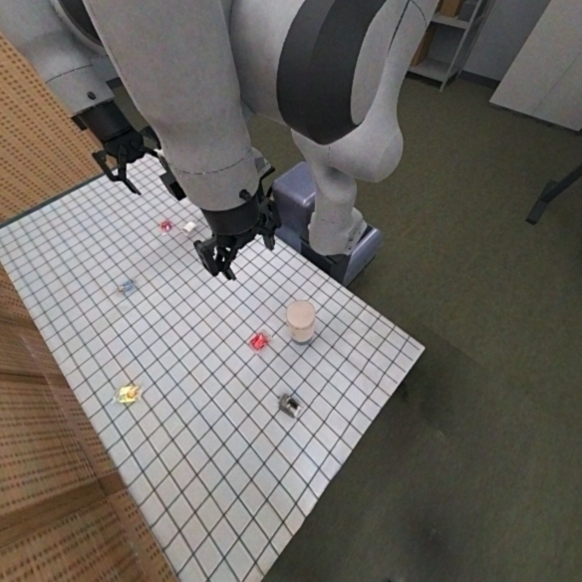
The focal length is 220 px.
Tell me the distance from the camera to the dark wrapped candy at <296, 408>. Use millimeters.
Answer: ~543mm
Is the point at <505, 416> more remote from the camera than the yellow wrapped candy at <137, 394>?
Answer: yes
How far back from the lens is the point at <371, 521> (millimeters)?
Answer: ~968mm
So is the point at <352, 563> further from the camera than 500mm, would you say?
Answer: yes
